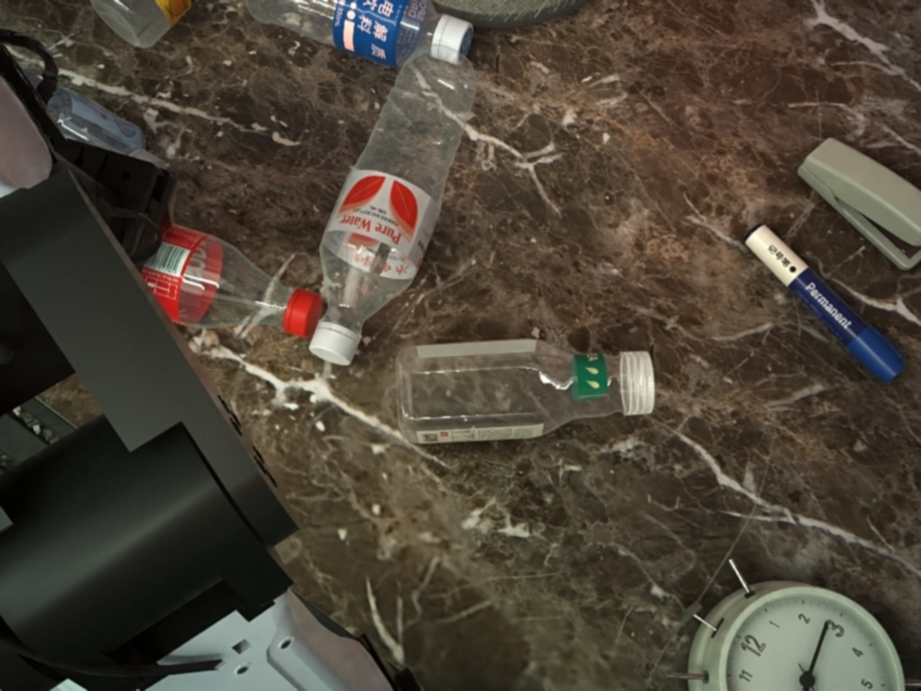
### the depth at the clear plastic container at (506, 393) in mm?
approximately 647mm

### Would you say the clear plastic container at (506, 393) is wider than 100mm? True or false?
false

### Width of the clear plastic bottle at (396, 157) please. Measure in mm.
approximately 64mm

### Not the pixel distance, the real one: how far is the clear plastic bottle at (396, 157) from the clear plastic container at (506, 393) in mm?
approximately 173mm

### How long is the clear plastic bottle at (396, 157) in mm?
approximately 207mm

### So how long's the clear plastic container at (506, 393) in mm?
approximately 146mm

